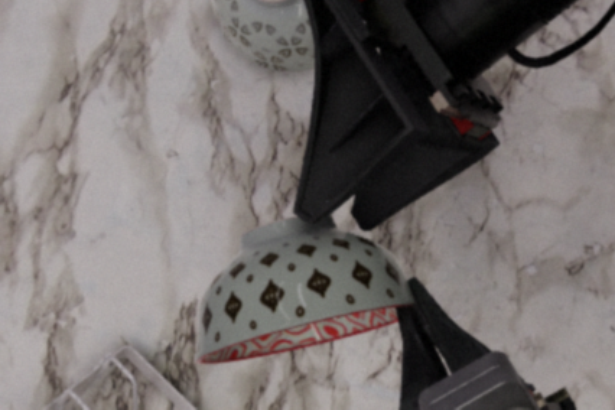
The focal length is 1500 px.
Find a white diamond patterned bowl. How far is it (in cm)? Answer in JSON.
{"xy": [319, 286], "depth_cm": 71.2}
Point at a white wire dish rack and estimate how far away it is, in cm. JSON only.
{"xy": [166, 387], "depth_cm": 102.4}
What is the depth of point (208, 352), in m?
0.72
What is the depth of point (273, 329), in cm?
70.2
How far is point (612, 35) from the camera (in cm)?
103.6
